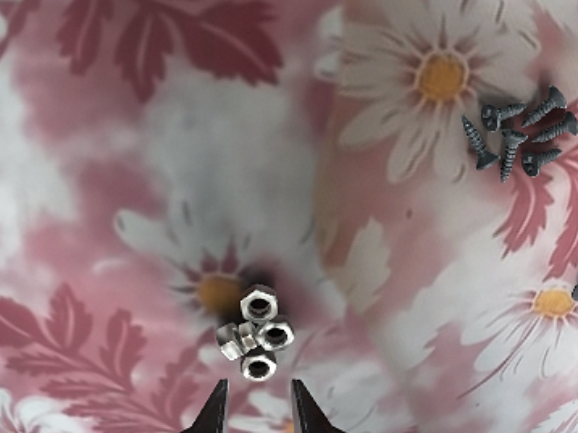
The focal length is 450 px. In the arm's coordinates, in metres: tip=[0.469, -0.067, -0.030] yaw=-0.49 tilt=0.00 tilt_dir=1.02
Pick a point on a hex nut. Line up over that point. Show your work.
Hex nut: pixel (262, 290)
Spot straight below the gripper: (259, 361)
Offset right in the image: about 0.001 m
Offset up in the image: about 0.029 m
Image right, in the arm's axes = (cos(yaw), sin(yaw)) = (cos(-0.49), sin(-0.49)) = (0.882, -0.471)
Image up, in the arm's axes = (-sin(yaw), cos(yaw)) = (0.471, 0.882)
Move = offset right * image right + offset up * image up = 0.001 * (0.882, -0.471) + 0.029 * (0.471, 0.882) = (0.015, 0.025) m
Target = tip + move = (0.469, -0.067) + (0.015, 0.025) = (0.484, -0.042) m
Length of the move = sqrt(0.015^2 + 0.025^2) = 0.029 m
Already lined up (within 0.02 m)? 0.029 >= 0.02, so no
